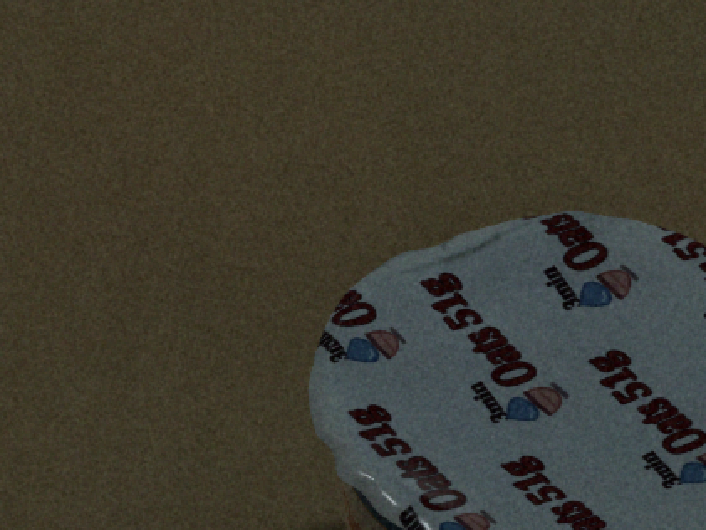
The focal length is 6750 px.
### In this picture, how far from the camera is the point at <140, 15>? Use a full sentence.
Relative to the camera, the point at <140, 15> sits at a depth of 1.53 metres.

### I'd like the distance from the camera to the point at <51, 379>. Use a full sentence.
The distance between the lens and the point at <51, 379> is 1.45 metres.

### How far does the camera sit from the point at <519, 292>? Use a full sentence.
From the lens, the point at <519, 292> is about 1.36 metres away.

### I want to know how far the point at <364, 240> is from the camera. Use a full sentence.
The depth at the point at <364, 240> is 1.48 metres.

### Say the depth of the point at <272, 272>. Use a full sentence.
The camera sees the point at <272, 272> at a depth of 1.48 metres.

